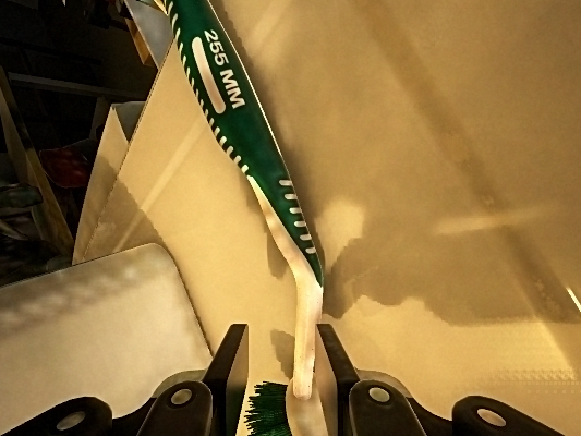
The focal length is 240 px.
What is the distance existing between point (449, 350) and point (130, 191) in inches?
9.69

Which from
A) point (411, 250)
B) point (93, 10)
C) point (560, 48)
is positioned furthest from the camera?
point (93, 10)

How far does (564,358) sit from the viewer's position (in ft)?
0.225

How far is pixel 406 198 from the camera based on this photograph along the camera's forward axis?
0.270 ft

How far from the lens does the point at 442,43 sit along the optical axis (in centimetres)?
6.6

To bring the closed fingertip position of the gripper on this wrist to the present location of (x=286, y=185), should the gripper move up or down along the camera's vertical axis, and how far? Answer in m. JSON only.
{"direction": "up", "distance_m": 0.065}

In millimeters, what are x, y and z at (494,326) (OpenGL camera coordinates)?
(63, -34, -76)

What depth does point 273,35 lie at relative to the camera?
0.315 ft

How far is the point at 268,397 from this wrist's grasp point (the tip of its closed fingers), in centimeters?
4.0

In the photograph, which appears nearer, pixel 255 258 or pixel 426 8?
pixel 426 8

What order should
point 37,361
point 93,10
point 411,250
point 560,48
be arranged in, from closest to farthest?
point 560,48 → point 411,250 → point 37,361 → point 93,10

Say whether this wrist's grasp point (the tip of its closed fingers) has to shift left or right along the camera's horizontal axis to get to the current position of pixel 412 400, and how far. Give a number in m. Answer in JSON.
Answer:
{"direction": "right", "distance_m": 0.033}

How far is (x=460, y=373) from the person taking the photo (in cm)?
8.5

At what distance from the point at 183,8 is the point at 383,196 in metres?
0.104

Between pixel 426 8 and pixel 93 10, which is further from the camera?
pixel 93 10

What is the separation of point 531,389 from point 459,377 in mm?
18

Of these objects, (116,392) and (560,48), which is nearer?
(560,48)

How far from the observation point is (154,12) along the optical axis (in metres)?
0.239

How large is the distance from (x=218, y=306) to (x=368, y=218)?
132 millimetres

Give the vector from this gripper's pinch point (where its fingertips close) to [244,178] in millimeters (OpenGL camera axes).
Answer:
(-21, 73, -30)

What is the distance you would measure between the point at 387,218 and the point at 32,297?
0.196m

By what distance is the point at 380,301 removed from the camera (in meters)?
0.096

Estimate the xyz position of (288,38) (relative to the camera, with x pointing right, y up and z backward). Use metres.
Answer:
(-0.001, 0.070, -0.093)

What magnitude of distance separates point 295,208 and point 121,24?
73.9 cm

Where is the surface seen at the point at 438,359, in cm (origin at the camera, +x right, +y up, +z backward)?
(5.3, -5.1, -8.9)

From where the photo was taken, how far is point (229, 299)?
6.31 inches

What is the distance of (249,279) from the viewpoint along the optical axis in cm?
14.3
